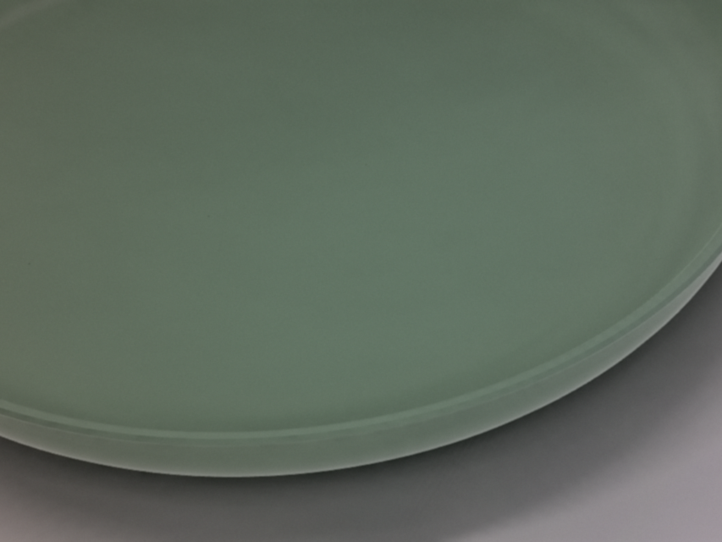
How far does the point at (355,62) lie from the point of view of this shot?
0.627 m
the depth at the point at (355,140)?
0.607 m
ok so the point at (587,6) and the point at (494,416), which one is further away from the camera in this shot
the point at (587,6)
Range to the point at (71,1)?
0.649 m
What's the distance from my viewpoint to the point at (99,49)?
0.637 m
What depth does the camera see the point at (594,60) at?
0.622 m
How far are the point at (99,49) and the point at (587,6) from each other?
0.107 m
